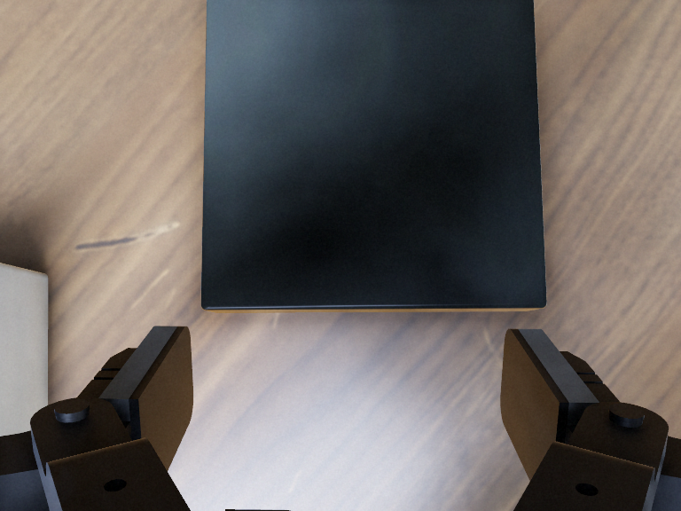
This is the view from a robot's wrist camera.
How big is the depth gap between the spot at pixel column 240, row 132 and the spot at pixel column 520, row 393, in inches? Just the number.
Answer: 3.9
Has the spot at pixel column 652, row 316 got more than 14 in of space between it and the camera? (Y/N)
Answer: N
Estimate the distance from the camera to the spot at pixel column 58, row 153. Answer in inches. Just the number.
Answer: 10.1
